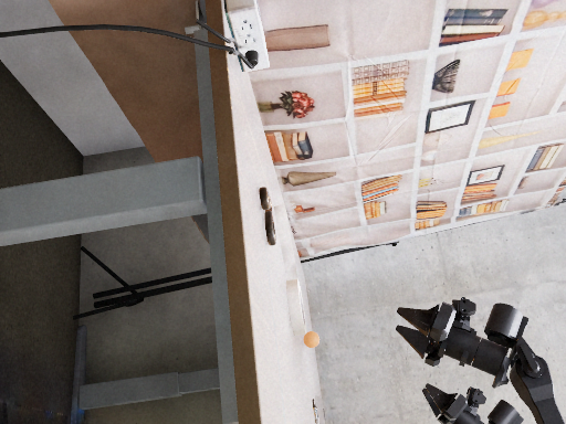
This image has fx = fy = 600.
Find which of the masking tape @ x=294, y=293 and the white power strip box @ x=245, y=12 lies farther from the camera.
1. the white power strip box
2. the masking tape
Answer:
2. the masking tape
Find which of the surface at x=500, y=118 and the scissors @ x=265, y=207 lies farther from the camera.
1. the scissors @ x=265, y=207
2. the surface at x=500, y=118
Answer:
2. the surface at x=500, y=118
Find which of the surface at x=540, y=264 and the surface at x=310, y=188 lies farther from the camera.
1. the surface at x=540, y=264
2. the surface at x=310, y=188
Answer:
1. the surface at x=540, y=264
Find which of the surface at x=438, y=9 and the surface at x=538, y=144 lies farther from the camera.
1. the surface at x=538, y=144
2. the surface at x=438, y=9
Answer:
1. the surface at x=538, y=144
Find which of the surface at x=398, y=222 and the surface at x=301, y=115 lies farther from the camera.
1. the surface at x=398, y=222
2. the surface at x=301, y=115
Answer:
1. the surface at x=398, y=222
How far would I have to move to get from the masking tape @ x=294, y=293 to the surface at x=540, y=264 in a straight line?
1. 4.3 feet
2. 2.1 feet
Answer:
1. 4.3 feet
Please determine how far apart the white power strip box @ x=245, y=12 and the surface at x=398, y=222 are.
1. 3.9 feet
2. 14.9 feet
3. 6.1 feet
4. 9.5 feet
Answer:
1. 3.9 feet
